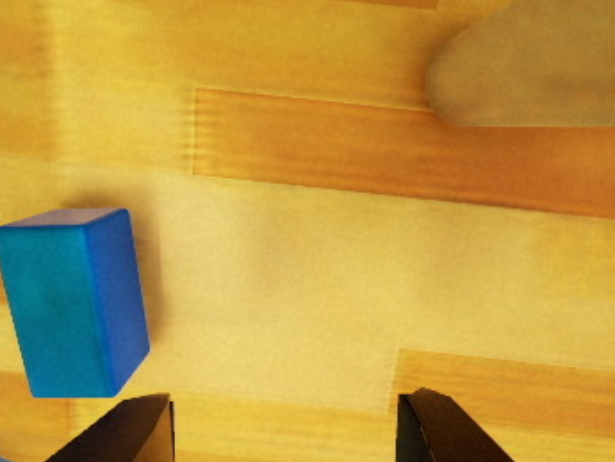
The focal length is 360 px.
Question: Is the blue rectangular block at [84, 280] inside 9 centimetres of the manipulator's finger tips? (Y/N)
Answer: Y

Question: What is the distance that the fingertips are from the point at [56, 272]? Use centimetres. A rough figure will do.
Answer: about 8 centimetres

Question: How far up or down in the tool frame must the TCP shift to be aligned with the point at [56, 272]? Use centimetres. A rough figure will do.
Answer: 3 centimetres up

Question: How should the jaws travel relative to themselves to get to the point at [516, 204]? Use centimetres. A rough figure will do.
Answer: 8 centimetres right, then 5 centimetres up, then 5 centimetres forward

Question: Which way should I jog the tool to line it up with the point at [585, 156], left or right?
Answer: right

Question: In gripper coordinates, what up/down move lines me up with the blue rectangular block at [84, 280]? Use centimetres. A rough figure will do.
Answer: 3 centimetres up

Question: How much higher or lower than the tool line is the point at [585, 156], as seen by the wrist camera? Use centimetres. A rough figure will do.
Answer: 6 centimetres up

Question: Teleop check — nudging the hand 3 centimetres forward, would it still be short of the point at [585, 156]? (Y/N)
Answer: Y

